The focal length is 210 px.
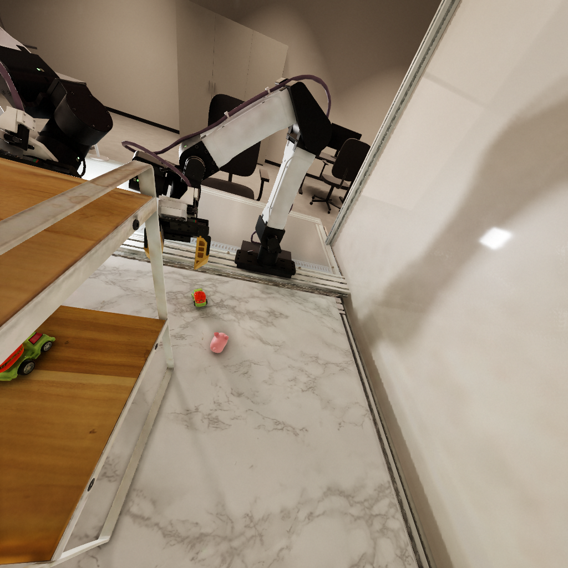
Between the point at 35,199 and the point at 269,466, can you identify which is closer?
the point at 35,199

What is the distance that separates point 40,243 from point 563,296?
0.503m

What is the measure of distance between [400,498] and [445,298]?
371mm

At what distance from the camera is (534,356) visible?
0.899 ft

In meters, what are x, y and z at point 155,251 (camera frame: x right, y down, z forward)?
(-0.132, -0.033, 0.211)

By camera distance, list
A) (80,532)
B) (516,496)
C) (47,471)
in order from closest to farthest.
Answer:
1. (47,471)
2. (80,532)
3. (516,496)

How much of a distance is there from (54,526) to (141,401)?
20.9 centimetres

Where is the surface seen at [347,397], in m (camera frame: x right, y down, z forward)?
(0.138, 0.247, 0.448)

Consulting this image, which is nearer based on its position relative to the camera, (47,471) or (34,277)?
(34,277)

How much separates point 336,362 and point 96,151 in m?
1.279

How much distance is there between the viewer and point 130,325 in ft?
0.862

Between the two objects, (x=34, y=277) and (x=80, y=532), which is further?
(x=80, y=532)

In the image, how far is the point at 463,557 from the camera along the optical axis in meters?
0.307

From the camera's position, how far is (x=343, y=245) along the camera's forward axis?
858 mm

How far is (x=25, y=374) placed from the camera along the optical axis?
19.6 cm

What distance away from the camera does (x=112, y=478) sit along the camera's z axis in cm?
27.3

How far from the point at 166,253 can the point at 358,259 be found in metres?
0.623

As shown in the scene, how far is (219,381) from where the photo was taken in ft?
1.302

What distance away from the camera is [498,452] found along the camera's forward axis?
0.291m

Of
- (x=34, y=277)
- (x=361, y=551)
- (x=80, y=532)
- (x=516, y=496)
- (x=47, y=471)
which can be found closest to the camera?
(x=34, y=277)

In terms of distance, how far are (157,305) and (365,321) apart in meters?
0.552

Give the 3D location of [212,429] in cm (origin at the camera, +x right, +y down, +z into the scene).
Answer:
(-11.8, 24.0, 34.2)

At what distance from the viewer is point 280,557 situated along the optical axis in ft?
0.872
